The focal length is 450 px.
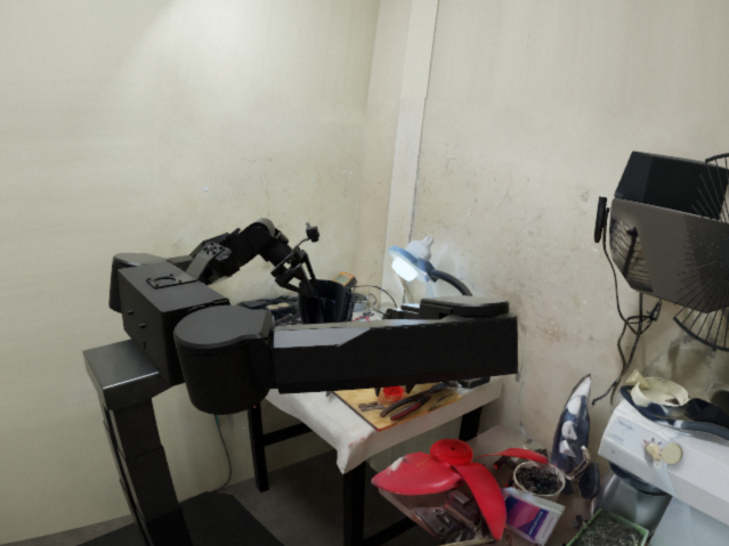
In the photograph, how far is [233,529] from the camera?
1.063m

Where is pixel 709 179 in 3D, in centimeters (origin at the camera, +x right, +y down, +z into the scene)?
(62.6, -18.2, 63.4)

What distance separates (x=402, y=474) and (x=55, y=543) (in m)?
1.289

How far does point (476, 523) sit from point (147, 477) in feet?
2.064

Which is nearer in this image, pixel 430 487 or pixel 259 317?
pixel 259 317

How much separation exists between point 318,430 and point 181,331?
1.537 feet

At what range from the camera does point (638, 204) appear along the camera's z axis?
0.643 m

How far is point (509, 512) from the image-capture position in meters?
0.766

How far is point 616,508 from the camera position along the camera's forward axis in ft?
2.286

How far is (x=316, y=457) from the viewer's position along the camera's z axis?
1758 millimetres

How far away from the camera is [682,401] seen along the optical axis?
656 millimetres

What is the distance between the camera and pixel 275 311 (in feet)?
4.455

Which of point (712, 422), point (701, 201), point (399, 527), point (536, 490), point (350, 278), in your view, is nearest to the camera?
point (712, 422)

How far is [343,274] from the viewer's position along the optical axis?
1.532 metres

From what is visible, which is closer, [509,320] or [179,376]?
[509,320]

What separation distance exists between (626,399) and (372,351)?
514 millimetres

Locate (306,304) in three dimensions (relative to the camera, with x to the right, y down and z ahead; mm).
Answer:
(-165, 89, 1256)
